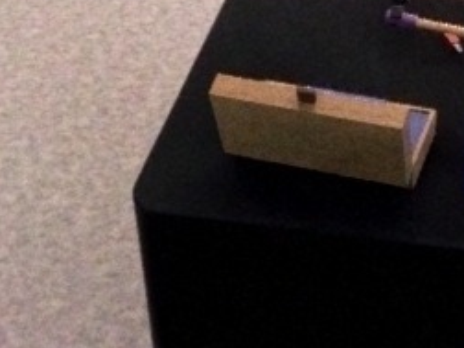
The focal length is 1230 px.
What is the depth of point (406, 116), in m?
1.532
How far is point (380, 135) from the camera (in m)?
1.542
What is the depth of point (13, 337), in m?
2.428
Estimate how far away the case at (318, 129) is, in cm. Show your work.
True size ~ 30.2 cm
Opposite edges: (213, 109), (428, 150)
Size in the image = sqrt((428 - 213)**2 + (150 - 109)**2) = 219 px
Depth = focal length * true size / size in the image = 1230 * 30.2 / 219 = 169.6 cm
